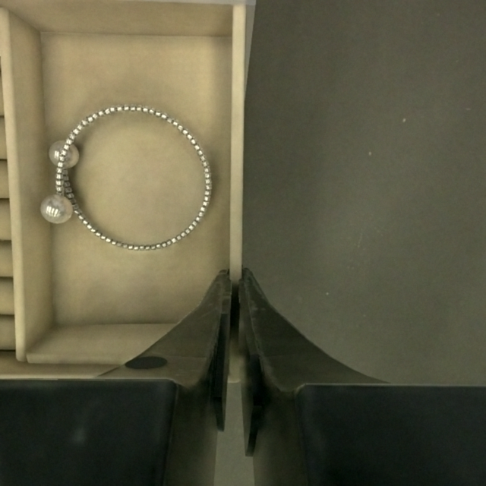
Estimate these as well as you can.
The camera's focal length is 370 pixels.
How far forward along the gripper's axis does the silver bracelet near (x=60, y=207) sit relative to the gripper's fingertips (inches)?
0.5 inches.

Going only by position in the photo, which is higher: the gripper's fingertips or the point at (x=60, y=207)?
The point at (x=60, y=207).

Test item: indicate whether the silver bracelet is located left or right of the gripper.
Left.

